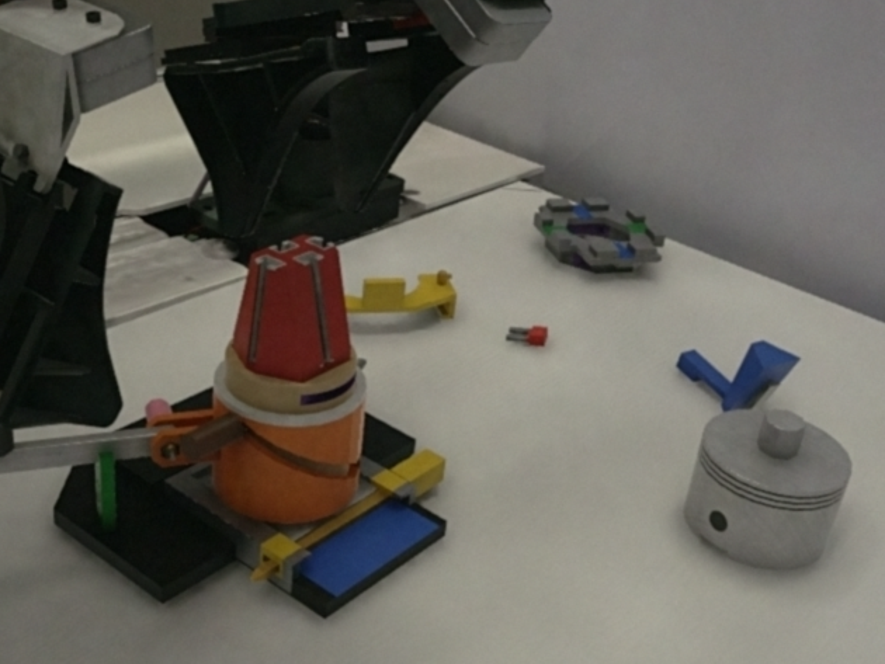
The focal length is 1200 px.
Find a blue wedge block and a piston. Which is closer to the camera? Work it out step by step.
Blue wedge block: at (767, 368), depth ≈ 79.4 cm
Piston: at (764, 472), depth ≈ 67.2 cm
Comparison: 67.2 < 79.4
Answer: piston
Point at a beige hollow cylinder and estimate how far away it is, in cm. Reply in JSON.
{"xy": [305, 395], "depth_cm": 61.1}
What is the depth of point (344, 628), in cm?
60.9
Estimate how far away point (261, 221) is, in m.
0.967
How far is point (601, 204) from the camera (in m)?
1.074
